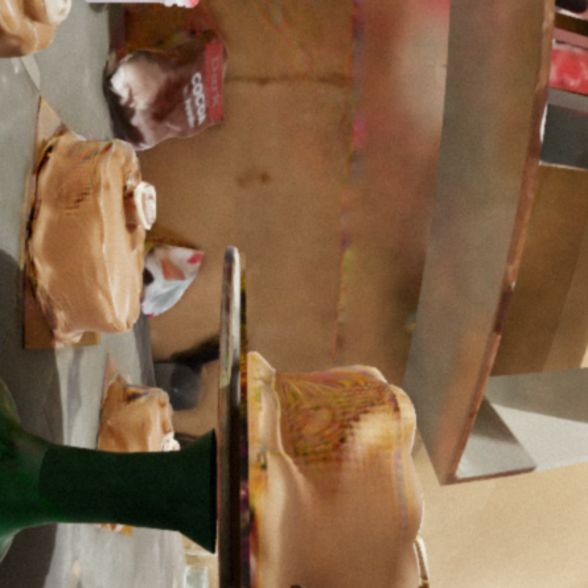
What depth would a depth sensor at the camera report for the cocoa bag @ (x=164, y=85) (cm)? Leave out the unit.
Answer:
56.3
Does pixel (x=198, y=254) or pixel (x=212, y=526) sit farther from the camera?
Answer:
pixel (x=198, y=254)
Which one is deeper in the image, pixel (x=135, y=394) or pixel (x=374, y=576)?
Answer:
pixel (x=135, y=394)
Checking: how far is pixel (x=420, y=505) from my camera right now (cm)? Leave out the unit.
Answer:
15.3
